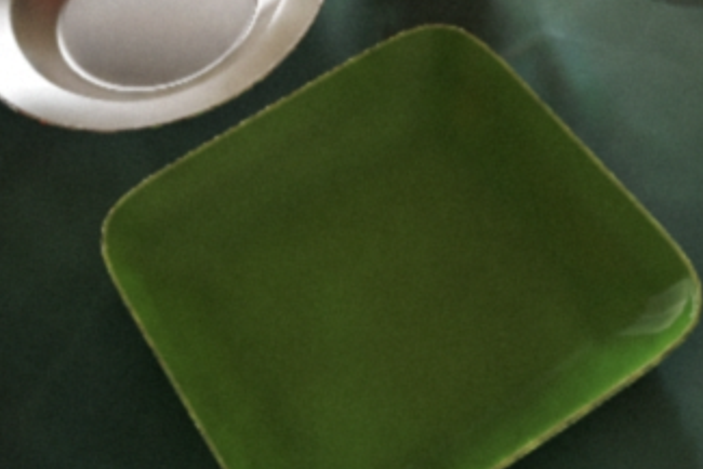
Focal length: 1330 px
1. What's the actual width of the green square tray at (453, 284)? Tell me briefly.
About 21.3 centimetres, judging by the image.
